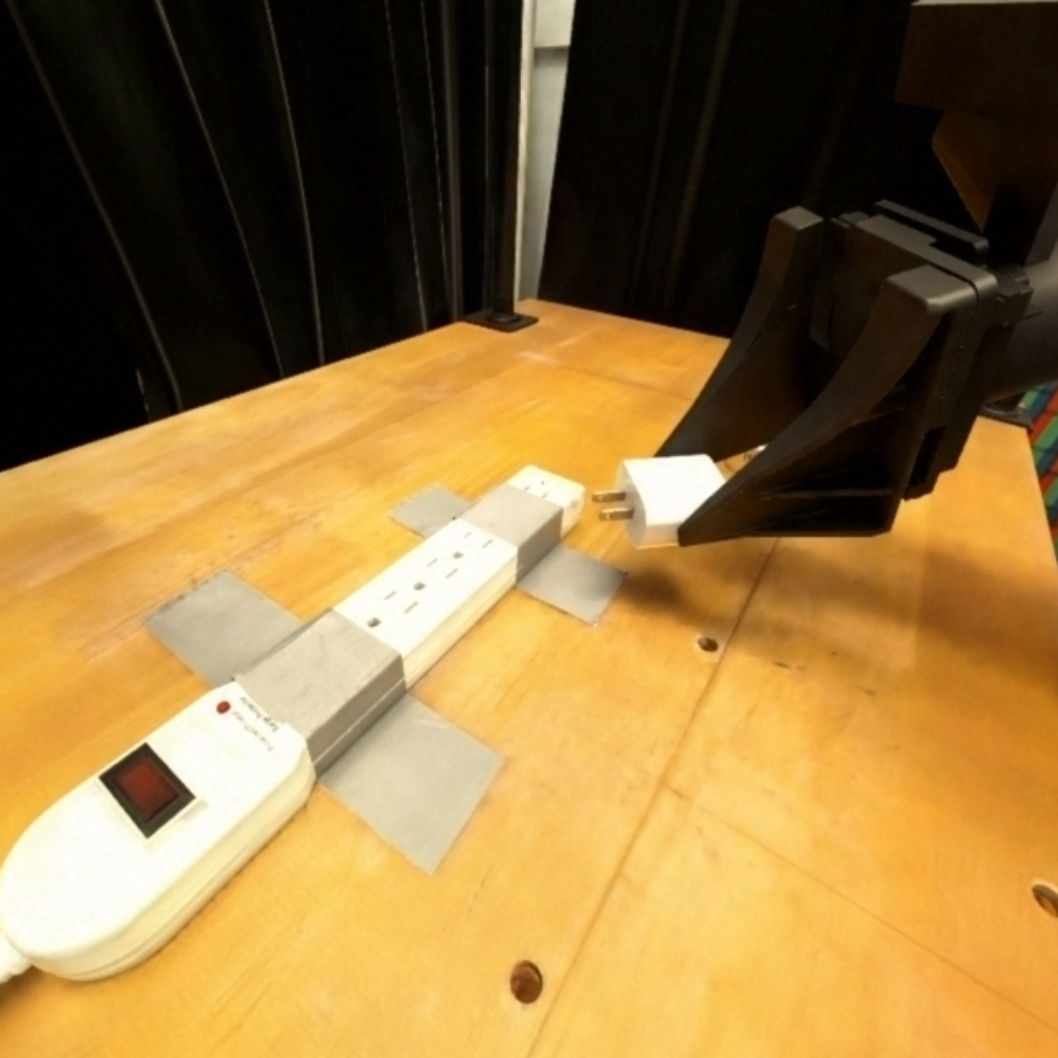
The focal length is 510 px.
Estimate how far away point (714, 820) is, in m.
0.19
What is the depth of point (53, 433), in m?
0.42
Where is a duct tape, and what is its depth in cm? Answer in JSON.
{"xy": [569, 569], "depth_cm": 29.3}
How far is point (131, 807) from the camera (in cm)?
15.3
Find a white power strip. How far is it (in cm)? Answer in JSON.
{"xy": [60, 913], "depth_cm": 13.6}
